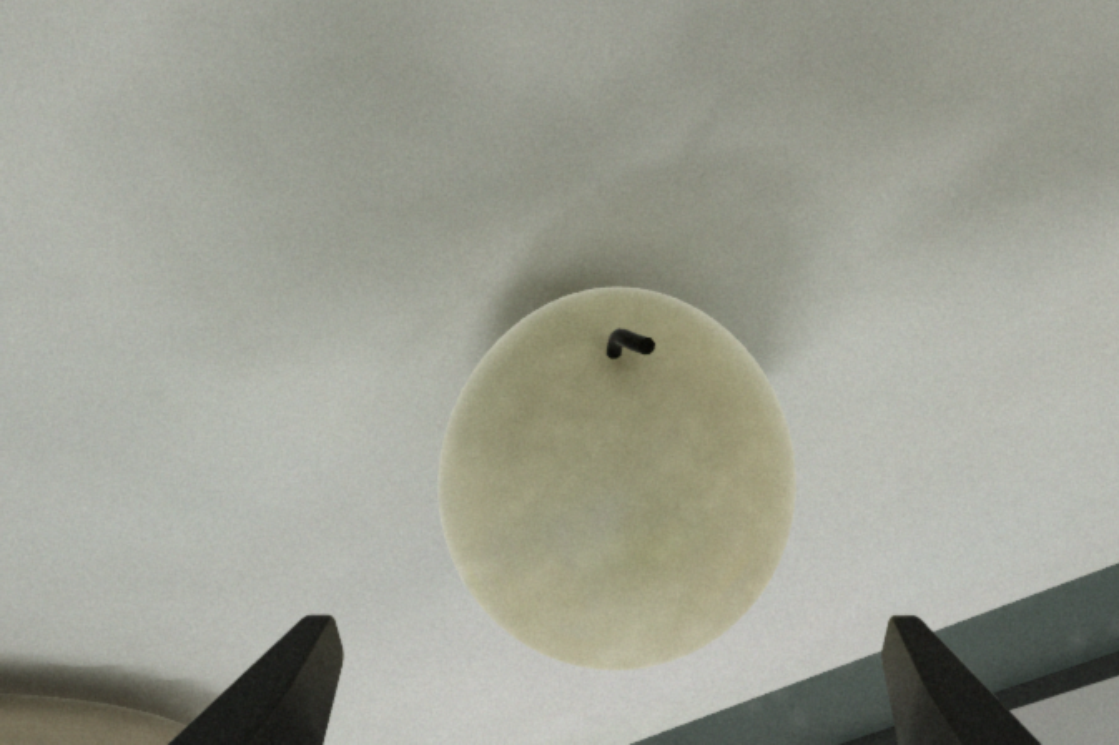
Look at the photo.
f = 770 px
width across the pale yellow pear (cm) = 6.9
